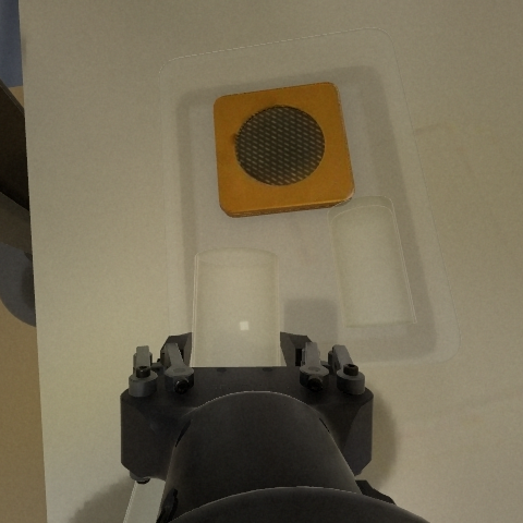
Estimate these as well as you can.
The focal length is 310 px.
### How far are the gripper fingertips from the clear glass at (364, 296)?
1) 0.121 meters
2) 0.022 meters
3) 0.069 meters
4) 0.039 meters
1

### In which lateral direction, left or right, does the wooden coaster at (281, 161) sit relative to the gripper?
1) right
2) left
1

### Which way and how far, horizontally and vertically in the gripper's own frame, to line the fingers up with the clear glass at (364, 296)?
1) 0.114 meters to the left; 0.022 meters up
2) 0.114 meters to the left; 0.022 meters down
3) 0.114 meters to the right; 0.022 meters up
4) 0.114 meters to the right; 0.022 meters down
3

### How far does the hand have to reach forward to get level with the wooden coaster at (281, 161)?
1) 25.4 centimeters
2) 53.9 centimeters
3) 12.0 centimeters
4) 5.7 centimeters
3

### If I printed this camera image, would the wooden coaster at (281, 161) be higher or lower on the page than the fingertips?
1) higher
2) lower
1

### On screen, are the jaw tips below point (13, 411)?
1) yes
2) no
2

